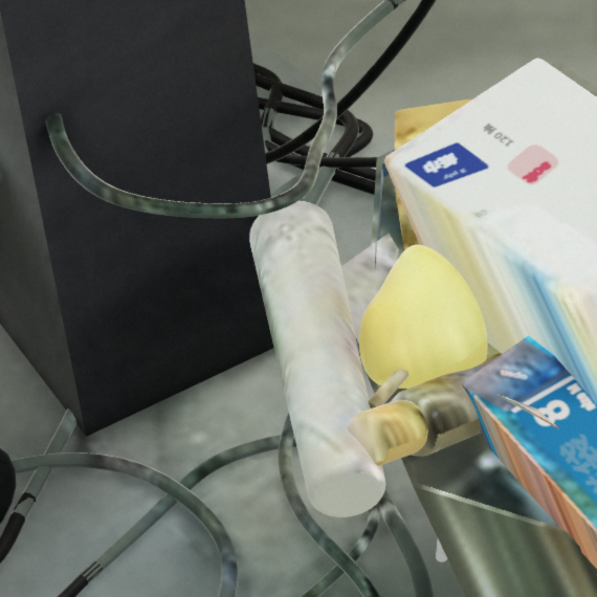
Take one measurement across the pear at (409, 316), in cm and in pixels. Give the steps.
Actual size ≈ 6.2 cm
Endpoints: (359, 333), (474, 296)
Apparent size = √((474 - 359)² + (333 - 296)²) = 121 px
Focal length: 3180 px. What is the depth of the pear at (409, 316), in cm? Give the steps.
Depth = focal length × actual size / apparent size = 3180 × 6.2 / 121 = 162.9 cm
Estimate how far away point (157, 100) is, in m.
1.752
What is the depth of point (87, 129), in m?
1.739
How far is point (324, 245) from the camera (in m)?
1.660
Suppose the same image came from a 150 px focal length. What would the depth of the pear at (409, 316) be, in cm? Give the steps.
Depth = focal length × actual size / apparent size = 150 × 6.2 / 121 = 7.7 cm
